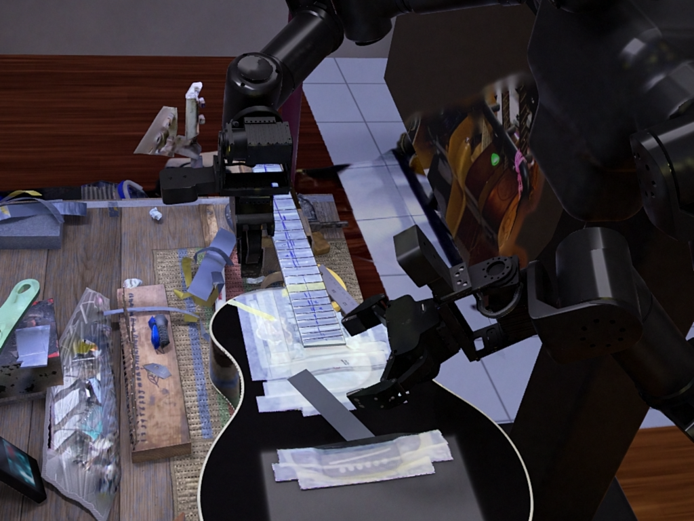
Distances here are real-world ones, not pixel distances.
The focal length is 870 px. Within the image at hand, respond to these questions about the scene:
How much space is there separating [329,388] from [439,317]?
0.221 m

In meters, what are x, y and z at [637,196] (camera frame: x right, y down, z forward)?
(0.364, -0.080, 1.091)

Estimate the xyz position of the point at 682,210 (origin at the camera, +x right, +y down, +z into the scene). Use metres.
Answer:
(0.335, -0.050, 0.871)

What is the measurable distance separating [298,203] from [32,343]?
47.7 cm

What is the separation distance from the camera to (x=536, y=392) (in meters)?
1.544

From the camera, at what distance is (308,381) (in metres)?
1.091

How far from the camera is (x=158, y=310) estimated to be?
1261 millimetres

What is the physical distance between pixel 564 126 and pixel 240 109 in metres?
0.433

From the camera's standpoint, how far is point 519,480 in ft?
3.327

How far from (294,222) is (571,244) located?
1.728 feet

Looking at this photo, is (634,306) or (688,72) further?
(688,72)

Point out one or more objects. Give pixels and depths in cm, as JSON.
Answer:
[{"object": "mint green brush", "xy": [15, 313], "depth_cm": 114.9}, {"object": "wooden fret wire holder board", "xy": [162, 422], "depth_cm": 111.0}]

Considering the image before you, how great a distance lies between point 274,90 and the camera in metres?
1.182

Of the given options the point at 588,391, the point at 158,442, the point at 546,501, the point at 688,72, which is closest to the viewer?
the point at 688,72

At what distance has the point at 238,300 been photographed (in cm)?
118.9

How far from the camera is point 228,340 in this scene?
113.1 centimetres

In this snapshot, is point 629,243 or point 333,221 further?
point 333,221

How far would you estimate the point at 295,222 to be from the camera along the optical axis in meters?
1.326
